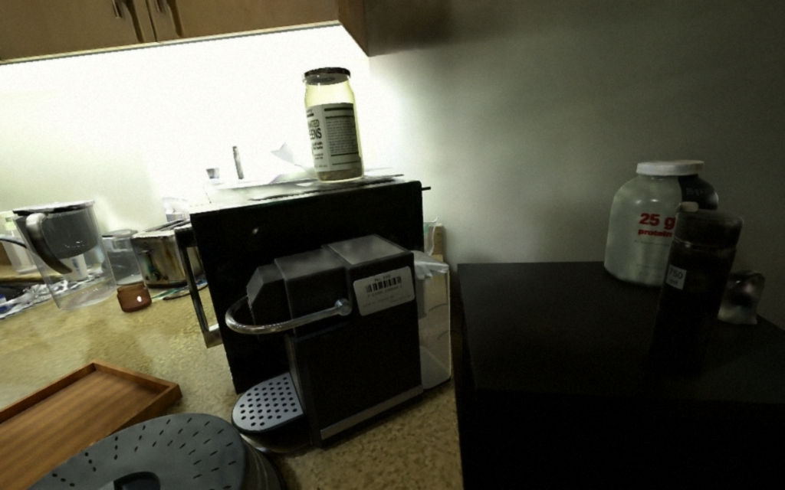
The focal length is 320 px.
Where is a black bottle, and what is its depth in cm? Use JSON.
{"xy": [701, 264], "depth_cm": 44.6}
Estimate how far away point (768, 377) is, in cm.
49.3
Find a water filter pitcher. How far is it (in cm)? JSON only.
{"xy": [70, 265], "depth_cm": 81.0}
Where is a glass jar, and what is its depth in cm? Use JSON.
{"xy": [339, 115], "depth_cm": 53.5}
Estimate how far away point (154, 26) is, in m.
0.659
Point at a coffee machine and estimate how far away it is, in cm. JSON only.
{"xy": [359, 304], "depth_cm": 37.6}
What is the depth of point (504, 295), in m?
0.805
